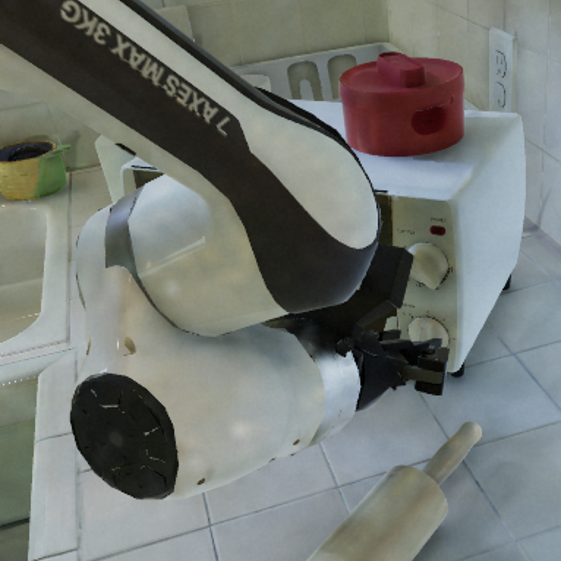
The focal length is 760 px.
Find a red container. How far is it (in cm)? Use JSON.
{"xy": [410, 88], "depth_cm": 69.9}
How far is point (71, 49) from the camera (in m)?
0.288
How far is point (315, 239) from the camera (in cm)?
36.4
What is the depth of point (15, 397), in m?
0.832
